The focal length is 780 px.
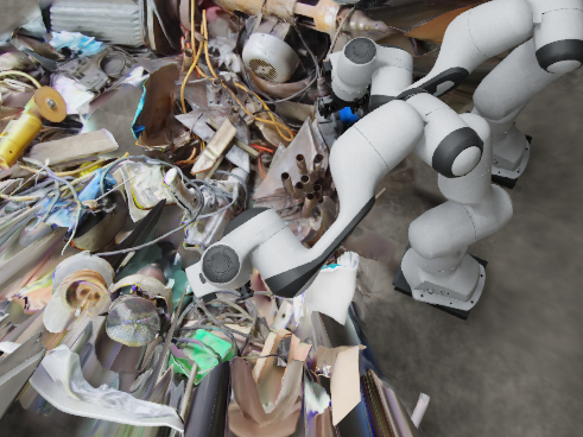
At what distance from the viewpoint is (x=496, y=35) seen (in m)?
1.584

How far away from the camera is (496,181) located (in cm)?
221.0

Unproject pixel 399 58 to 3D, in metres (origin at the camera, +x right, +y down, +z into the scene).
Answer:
(0.249, -0.368, 1.799)

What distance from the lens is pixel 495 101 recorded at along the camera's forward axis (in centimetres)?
186.0

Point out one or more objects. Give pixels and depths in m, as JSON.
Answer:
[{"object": "yellow angle grinder", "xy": [16, 141], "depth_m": 2.030}, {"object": "white plastic bag", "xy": [78, 396], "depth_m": 1.678}]

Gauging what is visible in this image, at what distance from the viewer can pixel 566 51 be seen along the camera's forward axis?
5.092 ft

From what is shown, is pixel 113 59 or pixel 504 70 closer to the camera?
pixel 504 70

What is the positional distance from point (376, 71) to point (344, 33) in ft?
1.090

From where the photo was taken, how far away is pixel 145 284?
5.876ft

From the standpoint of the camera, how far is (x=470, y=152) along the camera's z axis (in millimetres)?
1440

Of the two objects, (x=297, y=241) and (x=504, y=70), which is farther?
(x=504, y=70)

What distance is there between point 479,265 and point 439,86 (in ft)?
1.815

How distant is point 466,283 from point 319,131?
0.584 metres

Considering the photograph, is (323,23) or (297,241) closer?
(297,241)

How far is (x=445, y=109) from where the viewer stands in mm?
1486

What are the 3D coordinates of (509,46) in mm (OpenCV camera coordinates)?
(450, -354, 1609)

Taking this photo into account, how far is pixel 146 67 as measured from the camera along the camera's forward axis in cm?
214.0

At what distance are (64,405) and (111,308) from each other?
0.228 metres
